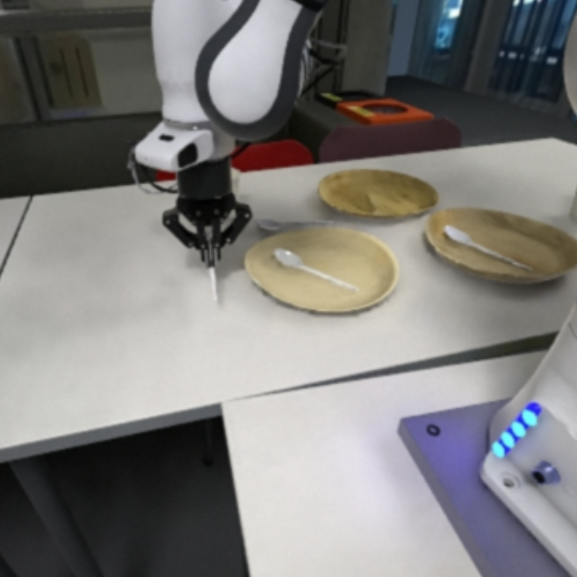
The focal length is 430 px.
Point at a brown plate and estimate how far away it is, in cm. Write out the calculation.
Pixel: (374, 197)
Endpoints: (319, 194), (438, 194)
Span in the image = 438 − 319 = 119 px
Actual span ≈ 25.9 cm
Distance from the camera = focal length × actual span / span in the image = 430 × 25.9 / 119 = 93.6 cm
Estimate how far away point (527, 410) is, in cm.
33.8
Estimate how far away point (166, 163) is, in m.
0.487
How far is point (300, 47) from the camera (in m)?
0.368
